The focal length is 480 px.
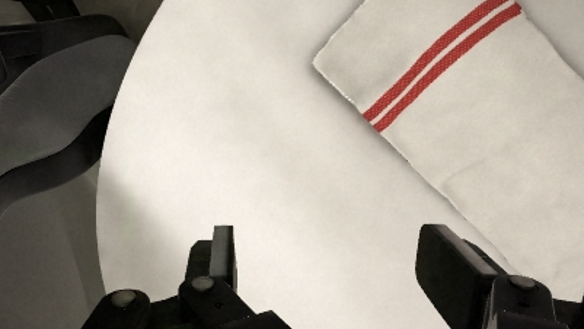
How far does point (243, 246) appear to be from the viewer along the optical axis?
0.500 metres

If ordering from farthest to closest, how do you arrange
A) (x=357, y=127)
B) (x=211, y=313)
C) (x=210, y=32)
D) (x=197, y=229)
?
(x=197, y=229) → (x=357, y=127) → (x=210, y=32) → (x=211, y=313)

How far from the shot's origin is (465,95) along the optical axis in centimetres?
43.0

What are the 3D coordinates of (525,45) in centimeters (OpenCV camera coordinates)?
(18.1, -9.3, 41.8)

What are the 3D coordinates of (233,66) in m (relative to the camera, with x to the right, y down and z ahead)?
(-0.052, -0.085, 0.425)

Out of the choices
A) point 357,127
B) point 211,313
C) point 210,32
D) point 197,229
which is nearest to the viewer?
point 211,313

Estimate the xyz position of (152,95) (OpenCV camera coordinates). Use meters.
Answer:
(-0.128, -0.063, 0.433)

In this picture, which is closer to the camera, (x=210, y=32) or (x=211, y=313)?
(x=211, y=313)

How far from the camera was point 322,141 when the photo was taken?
454 millimetres

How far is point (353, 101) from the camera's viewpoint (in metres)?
0.426

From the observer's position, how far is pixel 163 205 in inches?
18.89

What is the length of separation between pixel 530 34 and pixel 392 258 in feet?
0.766

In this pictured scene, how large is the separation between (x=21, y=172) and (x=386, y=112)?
0.301 meters

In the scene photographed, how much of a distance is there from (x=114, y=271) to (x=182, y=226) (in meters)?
0.103

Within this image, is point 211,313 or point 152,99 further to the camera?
point 152,99

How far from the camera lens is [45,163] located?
0.382 m

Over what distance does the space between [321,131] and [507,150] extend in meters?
0.163

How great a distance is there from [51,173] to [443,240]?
13.86 inches

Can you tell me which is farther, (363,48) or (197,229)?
(197,229)

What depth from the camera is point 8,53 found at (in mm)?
619

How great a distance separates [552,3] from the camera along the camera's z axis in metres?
0.411

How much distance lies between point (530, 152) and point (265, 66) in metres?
0.244

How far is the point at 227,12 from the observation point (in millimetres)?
407
